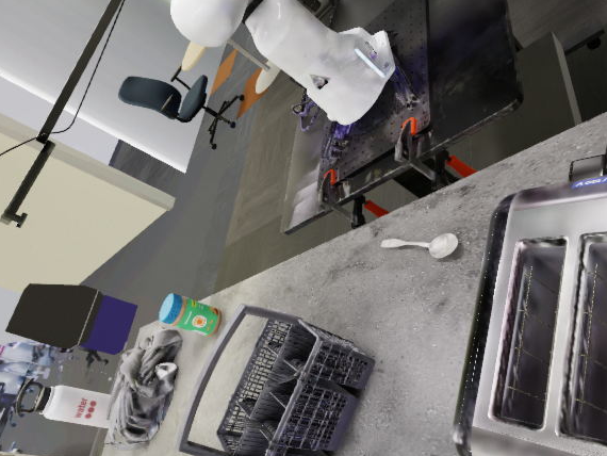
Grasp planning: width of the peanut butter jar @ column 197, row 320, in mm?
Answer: 71
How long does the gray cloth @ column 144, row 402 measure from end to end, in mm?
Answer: 378
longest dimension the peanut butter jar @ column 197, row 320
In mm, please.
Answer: 103
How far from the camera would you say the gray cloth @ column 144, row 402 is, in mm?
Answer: 1183
